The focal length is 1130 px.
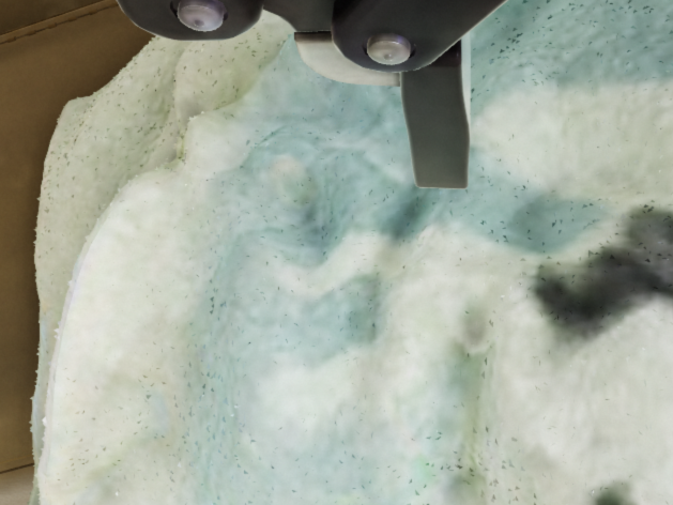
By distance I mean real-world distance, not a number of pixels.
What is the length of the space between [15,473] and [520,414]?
140 mm

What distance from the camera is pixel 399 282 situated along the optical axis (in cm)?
18.4

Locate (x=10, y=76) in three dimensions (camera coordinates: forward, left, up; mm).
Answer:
(272, 77, 42)

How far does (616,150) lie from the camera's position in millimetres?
188

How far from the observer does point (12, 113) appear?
0.881 ft

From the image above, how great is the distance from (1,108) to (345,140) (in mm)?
108

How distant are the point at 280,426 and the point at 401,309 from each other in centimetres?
2.7

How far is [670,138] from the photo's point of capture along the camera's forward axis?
0.18 metres

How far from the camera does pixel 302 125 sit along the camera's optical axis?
0.668ft

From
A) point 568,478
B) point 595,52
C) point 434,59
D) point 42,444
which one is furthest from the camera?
point 42,444

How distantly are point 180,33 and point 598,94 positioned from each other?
0.314ft

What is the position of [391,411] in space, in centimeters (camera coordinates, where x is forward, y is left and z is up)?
(18.1, -0.9, -2.5)

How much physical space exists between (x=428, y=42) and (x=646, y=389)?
7.1cm

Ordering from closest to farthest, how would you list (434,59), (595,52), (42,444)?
(434,59) → (595,52) → (42,444)

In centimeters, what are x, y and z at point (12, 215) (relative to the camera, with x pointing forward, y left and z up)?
(26.2, 7.3, 0.9)

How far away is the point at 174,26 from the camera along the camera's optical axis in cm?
11.5

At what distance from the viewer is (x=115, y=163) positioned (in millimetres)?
234

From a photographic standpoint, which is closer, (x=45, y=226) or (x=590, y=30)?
(x=590, y=30)

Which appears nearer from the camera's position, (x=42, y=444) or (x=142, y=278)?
(x=142, y=278)

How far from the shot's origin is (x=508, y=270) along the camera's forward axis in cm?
17.8

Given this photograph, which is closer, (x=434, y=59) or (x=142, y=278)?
(x=434, y=59)

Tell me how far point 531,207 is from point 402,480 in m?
0.05

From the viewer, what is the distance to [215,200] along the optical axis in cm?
20.0
